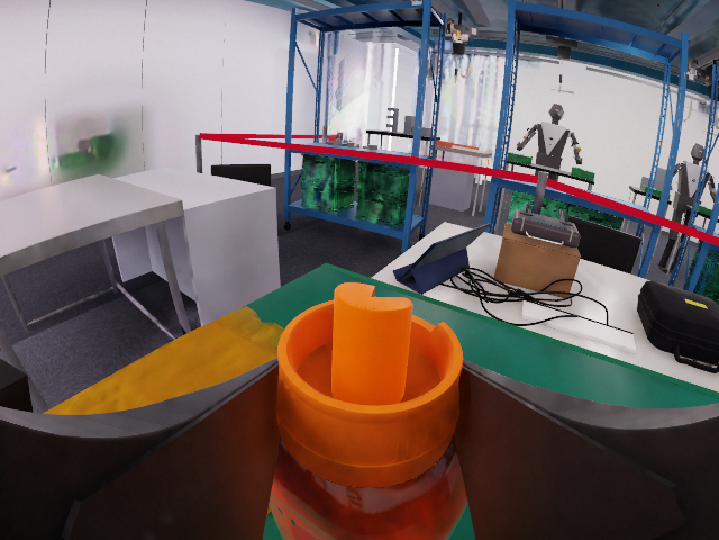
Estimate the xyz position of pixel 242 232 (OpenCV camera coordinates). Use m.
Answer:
(-0.529, -0.170, 1.541)

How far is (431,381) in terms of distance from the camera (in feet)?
0.33

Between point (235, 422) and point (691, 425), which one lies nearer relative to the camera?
point (691, 425)

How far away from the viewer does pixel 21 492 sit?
15 mm

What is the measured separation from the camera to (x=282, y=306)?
0.67 metres

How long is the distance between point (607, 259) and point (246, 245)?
68.05 inches

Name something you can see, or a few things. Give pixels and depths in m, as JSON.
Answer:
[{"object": "black case", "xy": [675, 311], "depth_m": 0.568}, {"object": "tablet", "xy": [417, 276], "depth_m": 0.769}, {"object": "flat white box", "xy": [609, 336], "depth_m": 0.621}]

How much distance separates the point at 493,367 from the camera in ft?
1.76

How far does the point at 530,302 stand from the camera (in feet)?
2.45

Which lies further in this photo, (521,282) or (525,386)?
(521,282)

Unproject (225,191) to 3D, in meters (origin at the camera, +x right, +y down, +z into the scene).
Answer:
(-0.617, -0.359, 1.532)

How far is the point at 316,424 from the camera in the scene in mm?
78

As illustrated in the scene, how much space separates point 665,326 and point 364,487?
81.7cm

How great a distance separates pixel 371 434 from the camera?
74 millimetres

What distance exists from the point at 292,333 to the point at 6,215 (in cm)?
180.0

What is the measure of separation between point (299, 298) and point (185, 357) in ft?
0.87

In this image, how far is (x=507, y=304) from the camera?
759mm

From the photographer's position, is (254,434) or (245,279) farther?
(245,279)
